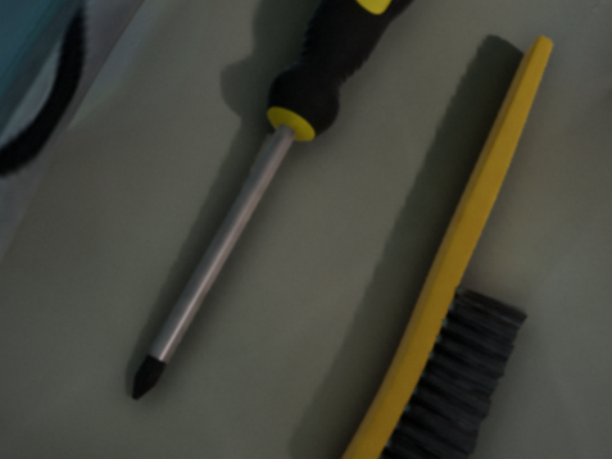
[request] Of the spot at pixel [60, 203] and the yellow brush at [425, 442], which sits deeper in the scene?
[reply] Between the yellow brush at [425, 442] and the spot at pixel [60, 203], the one that lies farther from the camera is the spot at pixel [60, 203].
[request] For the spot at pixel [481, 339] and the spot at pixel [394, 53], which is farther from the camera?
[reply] Ranking the spot at pixel [481, 339] and the spot at pixel [394, 53] by depth, the farther comes out as the spot at pixel [394, 53].
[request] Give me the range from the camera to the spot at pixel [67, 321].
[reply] The range from the camera to the spot at pixel [67, 321] is 8.0 inches.
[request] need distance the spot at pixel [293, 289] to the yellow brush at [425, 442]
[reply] The yellow brush at [425, 442] lies at a distance from the spot at pixel [293, 289] of about 2.4 inches.
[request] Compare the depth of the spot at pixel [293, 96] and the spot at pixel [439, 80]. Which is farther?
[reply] When the spot at pixel [293, 96] and the spot at pixel [439, 80] are compared by camera distance, the farther is the spot at pixel [439, 80].
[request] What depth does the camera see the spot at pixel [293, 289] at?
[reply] The range from the camera to the spot at pixel [293, 289] is 8.4 inches.
